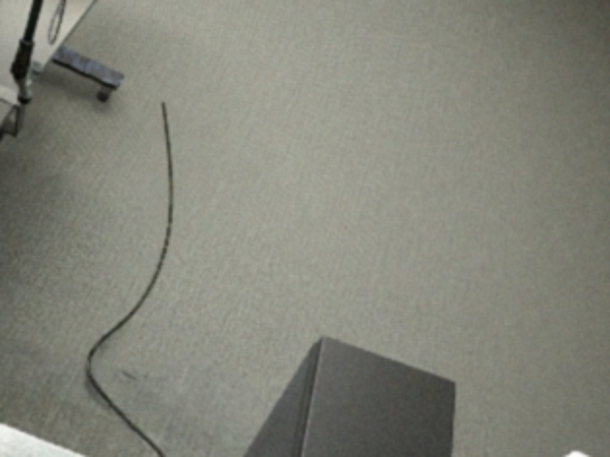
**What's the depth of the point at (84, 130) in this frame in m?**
In camera coordinates, the point at (84, 130) has a depth of 2.70 metres.

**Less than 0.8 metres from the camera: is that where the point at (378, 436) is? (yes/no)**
No

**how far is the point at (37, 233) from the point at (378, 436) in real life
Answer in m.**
Taking depth into account, the point at (378, 436) and the point at (37, 233) are 1.25 metres apart.

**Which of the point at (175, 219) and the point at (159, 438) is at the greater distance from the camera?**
Between the point at (175, 219) and the point at (159, 438), the object deeper in the scene is the point at (175, 219).

